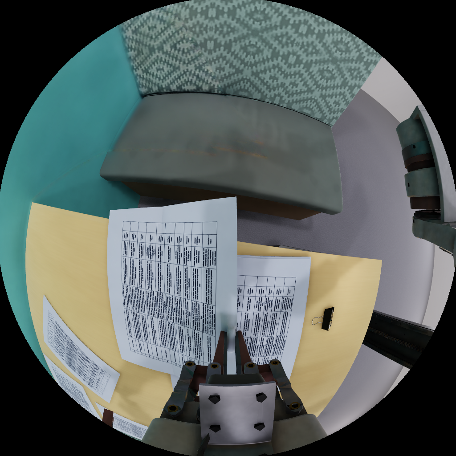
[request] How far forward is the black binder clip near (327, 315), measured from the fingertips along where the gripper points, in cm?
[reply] ~7 centimeters
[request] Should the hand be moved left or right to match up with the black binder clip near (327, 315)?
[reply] right
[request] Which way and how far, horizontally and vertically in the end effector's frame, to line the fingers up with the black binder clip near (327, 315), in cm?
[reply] right by 17 centimeters, down by 2 centimeters
